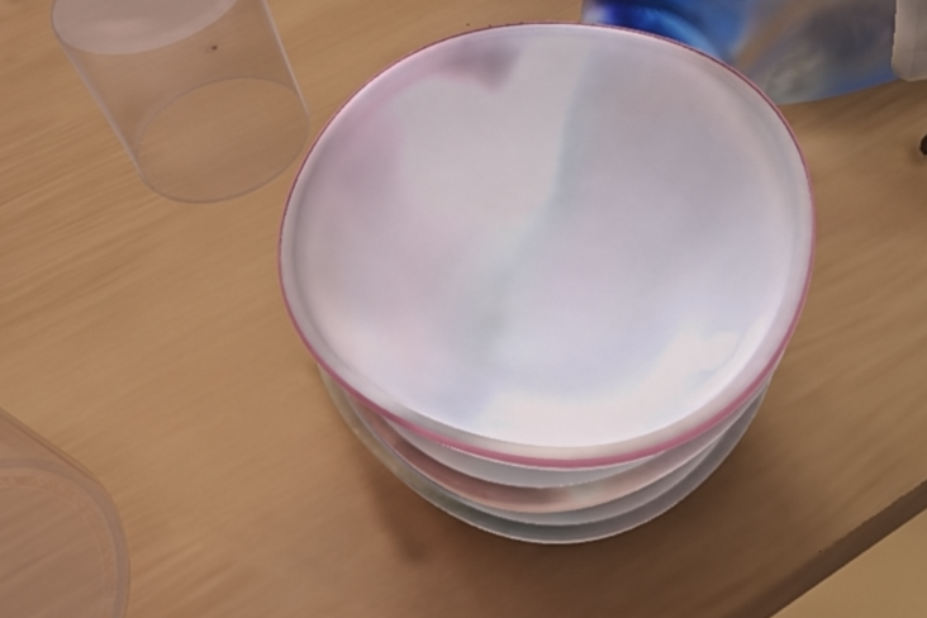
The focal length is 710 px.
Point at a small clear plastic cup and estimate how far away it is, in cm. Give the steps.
Location: (193, 88)
Endpoints: (101, 109), (274, 22)
Span in the image = √((274 - 101)² + (109 - 22)²) = 194 px
Real span ≈ 6.5 cm
Distance from the camera = focal length · real span / span in the image = 710 · 6.5 / 194 = 23.8 cm
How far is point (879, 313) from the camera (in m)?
0.214
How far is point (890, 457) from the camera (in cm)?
19.1
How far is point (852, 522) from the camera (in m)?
0.183
